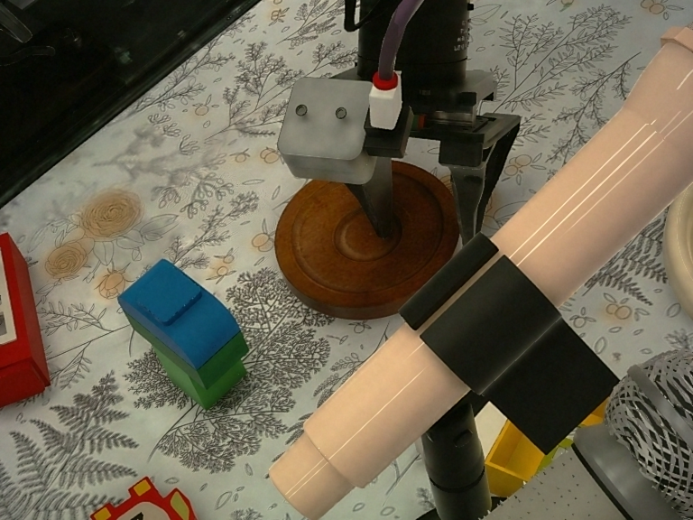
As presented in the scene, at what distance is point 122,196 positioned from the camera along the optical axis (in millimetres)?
824

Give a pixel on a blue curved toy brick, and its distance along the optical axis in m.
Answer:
(174, 311), 0.657 m

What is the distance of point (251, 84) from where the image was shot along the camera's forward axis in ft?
2.84

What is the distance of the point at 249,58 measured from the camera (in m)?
0.88

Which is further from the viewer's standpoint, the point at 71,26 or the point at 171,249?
the point at 71,26

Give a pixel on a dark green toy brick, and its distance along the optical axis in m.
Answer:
(240, 345), 0.679 m

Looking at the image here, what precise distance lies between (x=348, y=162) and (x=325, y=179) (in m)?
0.03

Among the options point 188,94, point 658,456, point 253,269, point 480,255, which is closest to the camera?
point 658,456

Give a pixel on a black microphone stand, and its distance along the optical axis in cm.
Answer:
(513, 333), 42.8 cm

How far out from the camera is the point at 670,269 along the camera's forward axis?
0.70m

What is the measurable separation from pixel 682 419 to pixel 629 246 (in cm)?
40.0

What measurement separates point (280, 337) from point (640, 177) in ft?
1.14

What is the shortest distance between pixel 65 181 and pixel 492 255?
0.47m

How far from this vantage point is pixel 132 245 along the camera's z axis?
0.80m

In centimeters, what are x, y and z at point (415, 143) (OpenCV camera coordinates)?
(4.3, -7.2, 80.7)

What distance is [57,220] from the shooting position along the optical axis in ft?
2.69

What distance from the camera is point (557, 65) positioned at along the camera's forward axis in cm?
82.6

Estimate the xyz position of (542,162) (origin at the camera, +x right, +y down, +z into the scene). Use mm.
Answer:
(118, -59, 780)

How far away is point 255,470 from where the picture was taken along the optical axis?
2.258 ft

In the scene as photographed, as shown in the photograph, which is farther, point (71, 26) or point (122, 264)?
point (71, 26)
